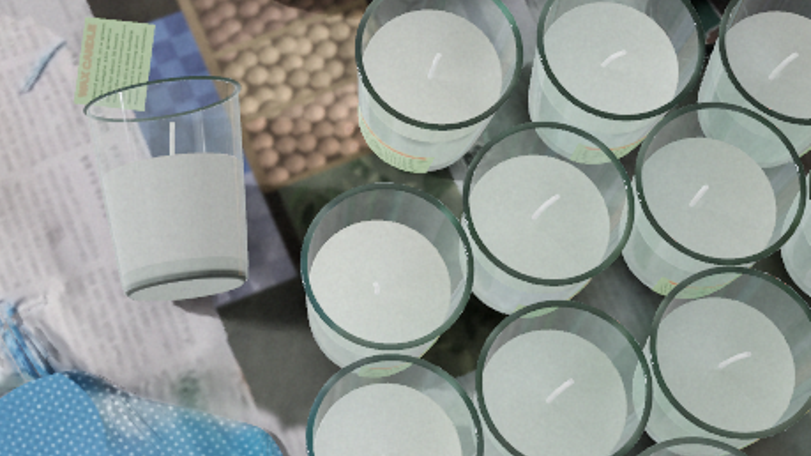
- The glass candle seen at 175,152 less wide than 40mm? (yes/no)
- no
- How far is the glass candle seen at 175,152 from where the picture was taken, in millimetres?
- 985mm
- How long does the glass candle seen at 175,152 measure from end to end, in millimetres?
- 96mm
